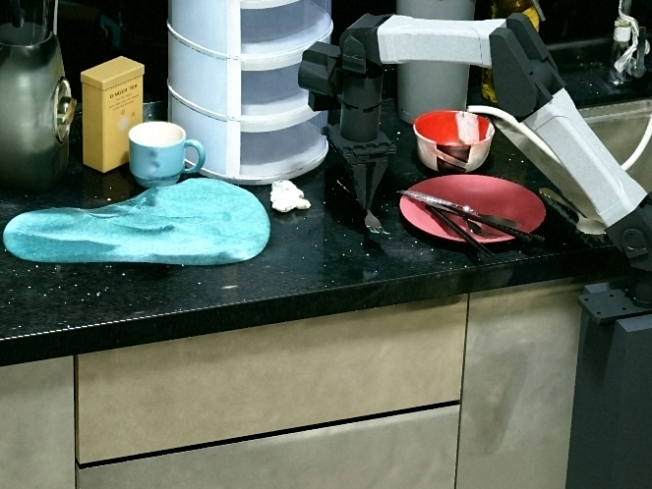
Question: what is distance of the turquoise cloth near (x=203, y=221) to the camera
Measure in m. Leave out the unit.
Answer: 3.80

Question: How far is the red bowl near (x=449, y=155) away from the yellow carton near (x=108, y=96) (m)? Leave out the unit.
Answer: 0.53

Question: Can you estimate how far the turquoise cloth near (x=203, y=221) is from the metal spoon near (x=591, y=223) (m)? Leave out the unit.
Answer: 0.59

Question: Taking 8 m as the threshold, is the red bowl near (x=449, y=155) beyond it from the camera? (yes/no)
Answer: No

